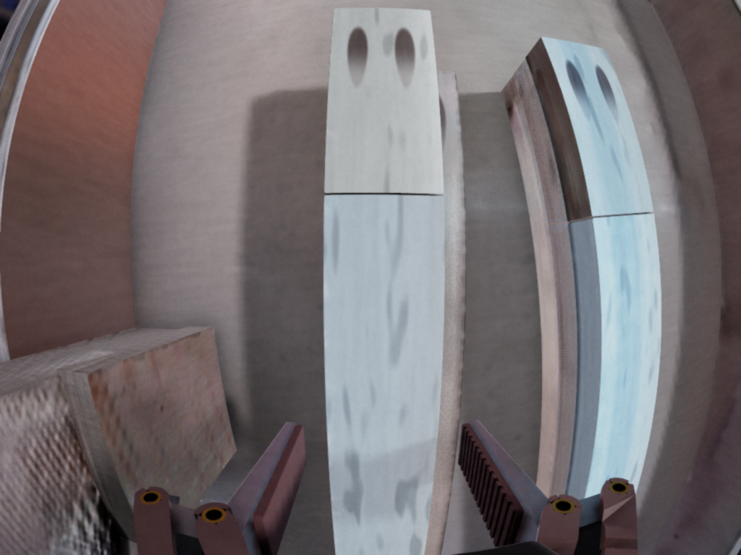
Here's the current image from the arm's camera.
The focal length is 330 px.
Relative to the gripper's fingertips, the wooden offcut at pixel (529, 87) is positioned eight centimetres to the right, seventeen centimetres up and two centimetres forward.
The forward distance from the fingertips along the gripper's axis to the spot at (263, 377) is five centimetres.
The gripper's vertical error to the spot at (215, 126), expressed in its own frame, is sixteen centimetres up.
The remaining forward travel before the fingers are even with the spot at (186, 161) is five centimetres.
The left/right gap between the gripper fingers and the spot at (215, 126) measures ten centimetres to the left.
The planar move that aligns the end effector with the spot at (186, 161) is twelve centimetres to the left and fourteen centimetres up.
